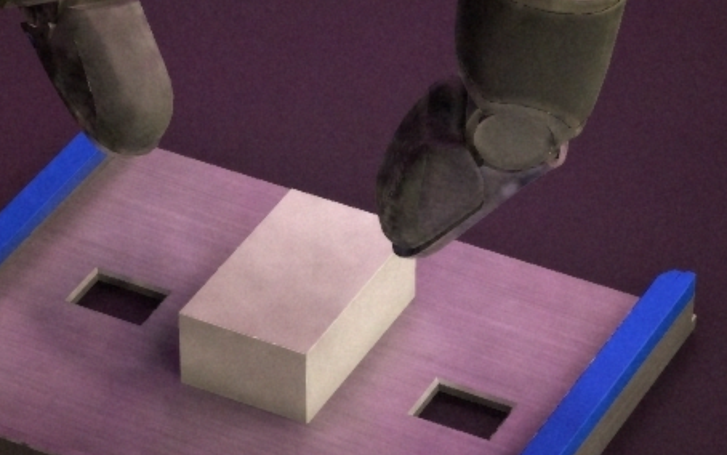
The spot at (216, 20) lies at roughly 71.6 cm from the camera.
The spot at (47, 237) lies at roughly 65.9 cm from the camera.
The distance between the lens and the spot at (305, 153) is 68.4 cm.
Looking through the camera, the spot at (423, 276) is about 65.2 cm away.
From the spot at (208, 342) to the spot at (532, 399) it is 5.0 cm.
From where the picture was taken, the spot at (255, 29) is about 71.3 cm away.
Judging by eye, the spot at (532, 399) is 62.7 cm from the camera.
The spot at (208, 342) has a depth from the camera of 62.2 cm.
